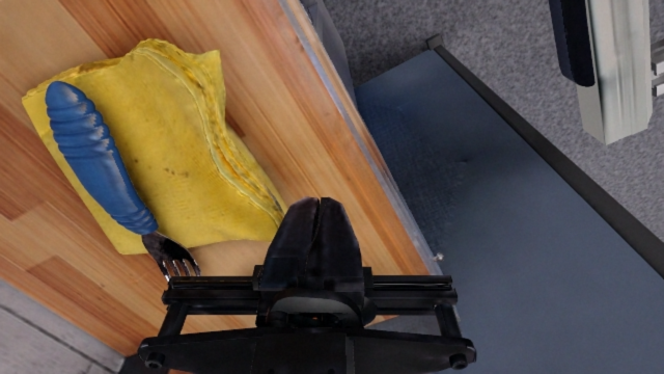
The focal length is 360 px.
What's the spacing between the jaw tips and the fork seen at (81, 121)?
0.11m
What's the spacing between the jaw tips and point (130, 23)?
0.11m
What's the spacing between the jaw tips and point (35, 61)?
0.14m
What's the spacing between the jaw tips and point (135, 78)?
0.09m
